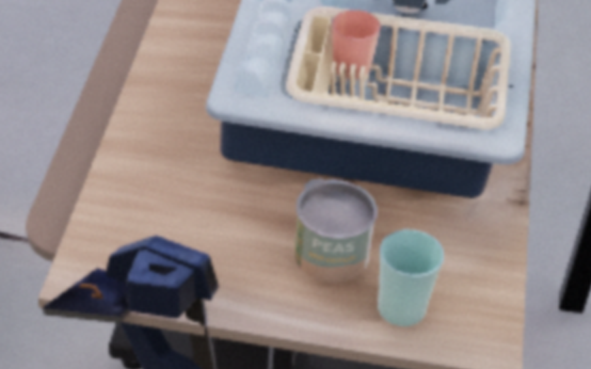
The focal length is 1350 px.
Operator: Depth ordering question: the red cup seen at 346,35 in front of the green cup seen at 402,301 relative to the camera? True or false?
Robot: false
Operator: Depth ordering question: the yellow dish rack seen at 312,84 in front of pixel 169,299 relative to the camera? True or false?
Robot: false
Operator: Depth ordering question: pixel 216,114 in front of pixel 560,293 relative to the camera? True or false?
Robot: true
Operator: What is the depth value of the can seen at 329,254? [cm]
Robot: around 110 cm
Operator: What is the depth value of pixel 489,173? [cm]
Robot: around 119 cm
Operator: Estimate the distance between the camera and pixel 502,41. [cm]
Robot: around 122 cm
Operator: How far off is pixel 519,41 from whoever took this picture? [cm]
Robot: around 124 cm
Operator: Compute the depth of pixel 389,97 in camera coordinates. [cm]
Robot: around 124 cm
